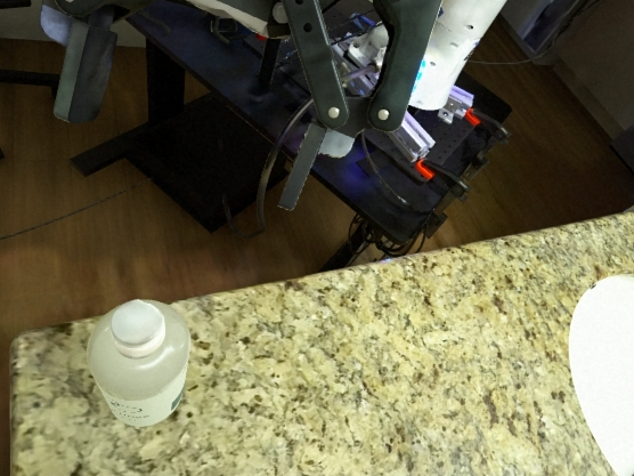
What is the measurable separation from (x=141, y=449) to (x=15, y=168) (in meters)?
1.319

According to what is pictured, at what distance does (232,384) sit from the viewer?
36.9cm

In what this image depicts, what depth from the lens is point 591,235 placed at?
640 millimetres

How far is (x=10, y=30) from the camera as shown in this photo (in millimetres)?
1542

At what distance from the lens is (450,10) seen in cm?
63.9

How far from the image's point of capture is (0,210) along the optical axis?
4.021 feet

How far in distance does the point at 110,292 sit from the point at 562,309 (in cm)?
112.8

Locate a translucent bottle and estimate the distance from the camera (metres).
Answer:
[154,381], 0.236 metres

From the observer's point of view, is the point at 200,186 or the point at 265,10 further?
the point at 200,186

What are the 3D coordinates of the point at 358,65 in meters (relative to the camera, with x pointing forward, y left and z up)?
(0.776, -0.080, 0.330)

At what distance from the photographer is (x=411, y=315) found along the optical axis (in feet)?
1.513

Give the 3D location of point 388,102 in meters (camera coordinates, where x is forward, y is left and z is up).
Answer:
(0.153, -0.027, 0.051)

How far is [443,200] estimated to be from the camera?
76.0 cm

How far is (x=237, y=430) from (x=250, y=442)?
0.046 ft

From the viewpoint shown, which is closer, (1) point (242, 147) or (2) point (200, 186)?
(2) point (200, 186)

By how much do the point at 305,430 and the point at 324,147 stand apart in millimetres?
289

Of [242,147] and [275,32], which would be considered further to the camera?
[242,147]

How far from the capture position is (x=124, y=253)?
4.155ft
